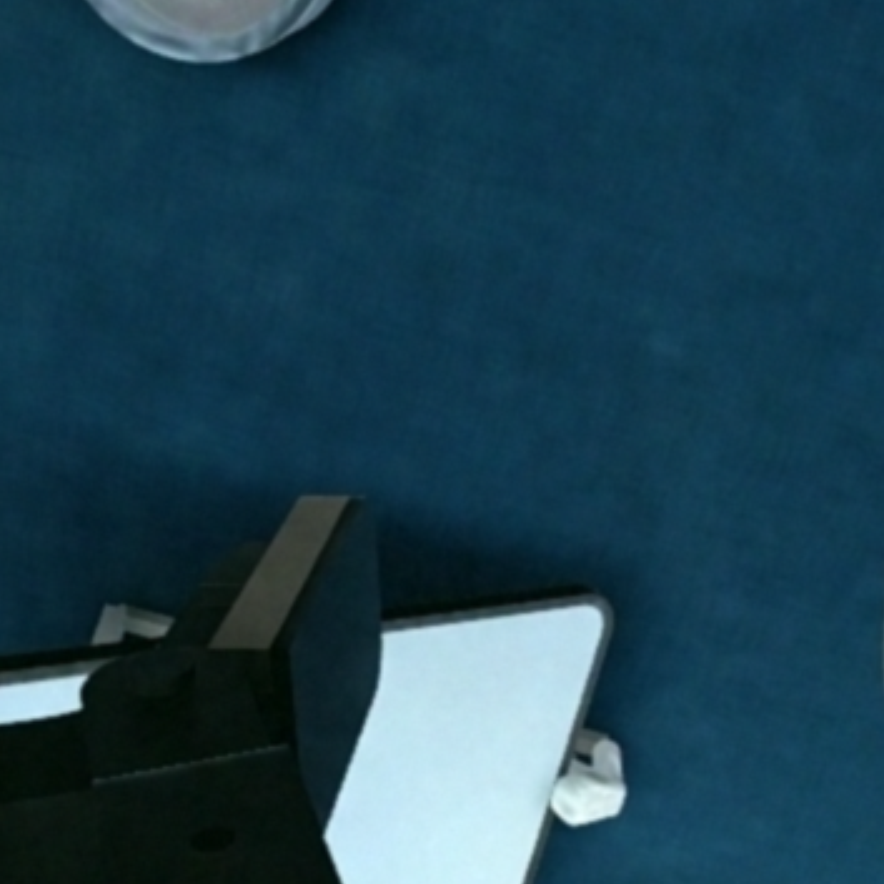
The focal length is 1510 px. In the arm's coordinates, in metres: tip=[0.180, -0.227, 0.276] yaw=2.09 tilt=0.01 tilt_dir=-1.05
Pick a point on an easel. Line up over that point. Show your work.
Easel: pixel (577, 802)
Where the gripper would land: (646, 180)
Error right in the picture ≈ -0.016 m
Error up in the picture ≈ -0.159 m
Picture right, in the arm's axes = (cos(yaw), sin(yaw)) = (cos(2.09), sin(2.09)) = (-0.496, 0.868)
Picture up, in the arm's axes = (-sin(yaw), cos(yaw)) = (-0.868, -0.496)
Move = error right × picture right + error up × picture up = -0.016 × (-0.496, 0.868) + (-0.159) × (-0.868, -0.496) = (0.146, 0.065) m
Target = tip + move = (0.180, -0.227) + (0.146, 0.065) = (0.326, -0.162) m
Length of the move = √(0.146² + 0.065²) = 0.160 m
Lined up before the move (within 0.02 m)? 0.160 ≥ 0.02, so no
